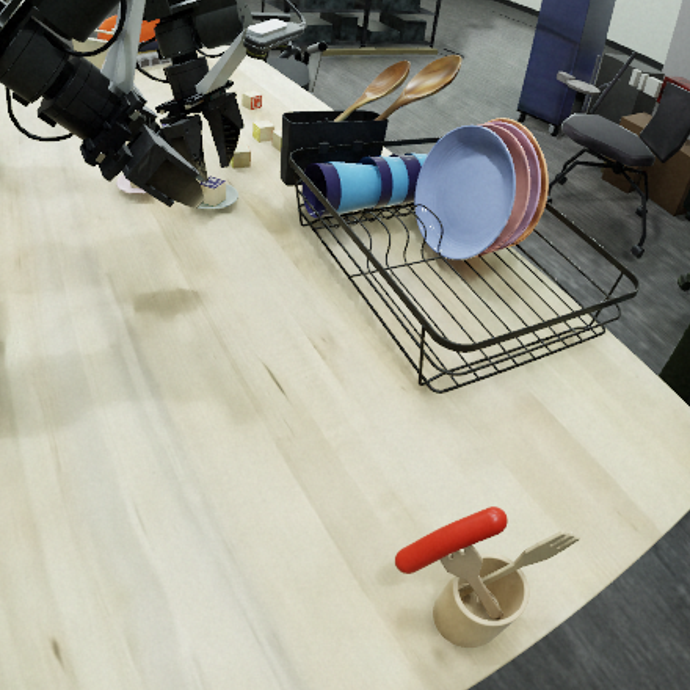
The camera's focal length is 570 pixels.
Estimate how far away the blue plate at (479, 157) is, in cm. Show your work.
Real span ≈ 17.2 cm
Opposite edges: (465, 125), (465, 258)
Apparent span = 258 - 125 = 133 px
Depth = focal length · real span / apparent span = 570 · 17.2 / 133 = 73.7 cm
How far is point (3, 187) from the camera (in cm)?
82.0
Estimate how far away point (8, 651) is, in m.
0.318
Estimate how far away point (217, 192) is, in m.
0.793
